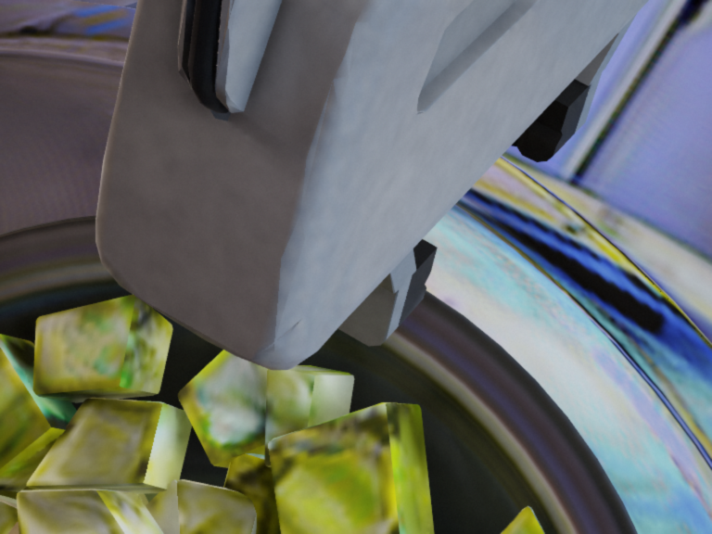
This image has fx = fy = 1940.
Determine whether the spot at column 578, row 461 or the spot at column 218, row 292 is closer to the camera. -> The spot at column 218, row 292.
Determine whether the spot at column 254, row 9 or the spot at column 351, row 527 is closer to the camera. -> The spot at column 254, row 9.
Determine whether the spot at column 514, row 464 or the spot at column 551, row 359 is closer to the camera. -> The spot at column 514, row 464.
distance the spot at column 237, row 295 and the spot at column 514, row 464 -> 14.6 centimeters.
